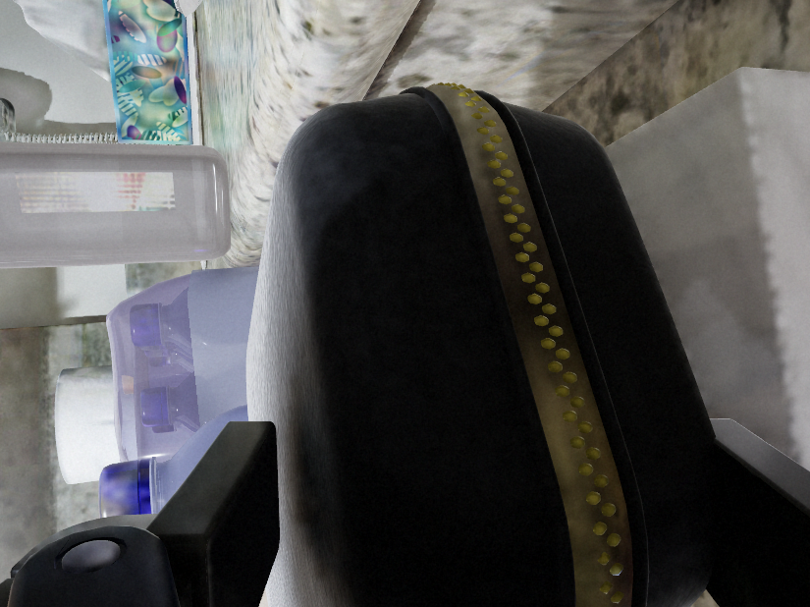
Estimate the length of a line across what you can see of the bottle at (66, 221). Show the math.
Actual span ≈ 6.8 cm
Opposite edges: (66, 143), (66, 266)
Span in the image = 266 - 143 = 123 px
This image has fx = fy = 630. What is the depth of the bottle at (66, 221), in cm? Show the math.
Distance = focal length · actual span / span in the image = 630 · 6.8 / 123 = 34.8 cm
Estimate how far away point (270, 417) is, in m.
0.123
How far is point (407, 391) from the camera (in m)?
0.077
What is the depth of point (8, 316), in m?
0.912
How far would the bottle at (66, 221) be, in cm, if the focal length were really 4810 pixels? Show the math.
Distance = focal length · actual span / span in the image = 4810 · 6.8 / 123 = 265.9 cm
